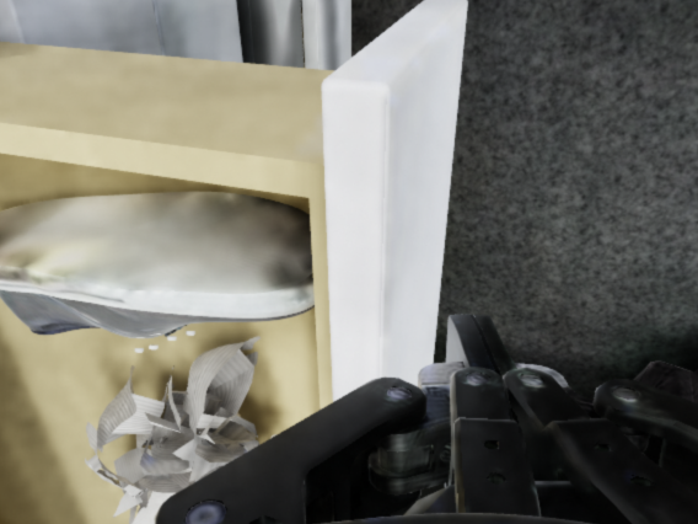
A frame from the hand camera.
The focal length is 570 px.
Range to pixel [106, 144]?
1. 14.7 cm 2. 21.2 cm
2
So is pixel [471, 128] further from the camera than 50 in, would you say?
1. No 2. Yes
1
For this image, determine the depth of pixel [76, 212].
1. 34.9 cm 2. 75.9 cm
1
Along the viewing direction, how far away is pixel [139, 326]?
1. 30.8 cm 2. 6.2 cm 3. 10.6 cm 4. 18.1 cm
1
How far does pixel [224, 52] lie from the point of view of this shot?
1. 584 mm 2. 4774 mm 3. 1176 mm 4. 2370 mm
1
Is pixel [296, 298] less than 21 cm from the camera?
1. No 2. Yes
1
